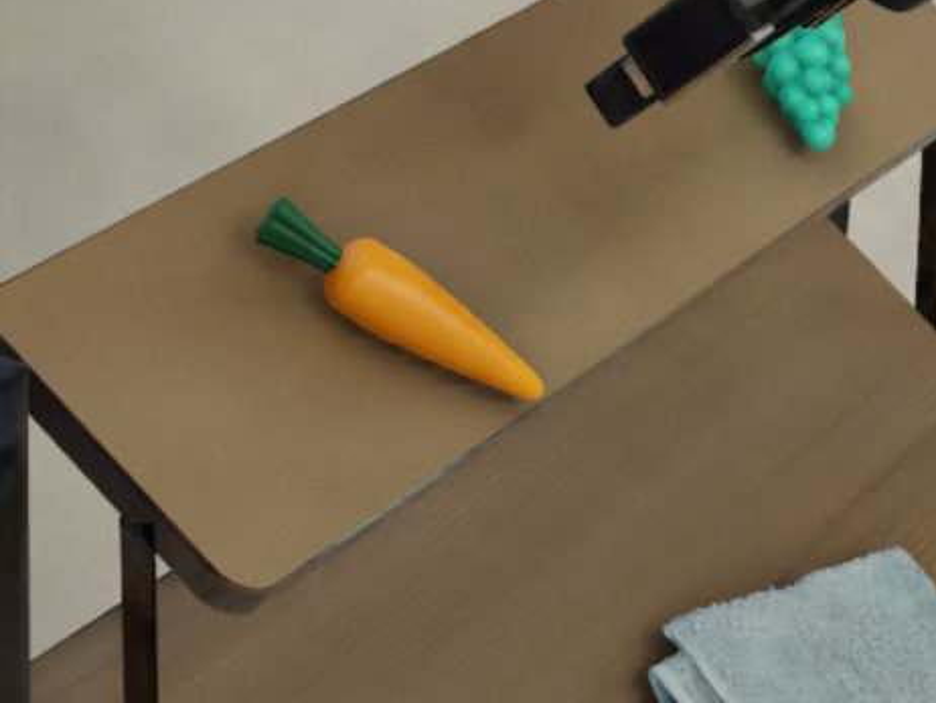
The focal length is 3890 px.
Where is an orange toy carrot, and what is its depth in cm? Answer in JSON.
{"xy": [394, 308], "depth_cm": 146.1}
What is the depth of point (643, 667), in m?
1.642
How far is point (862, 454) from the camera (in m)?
1.820
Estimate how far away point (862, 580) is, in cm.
172.3
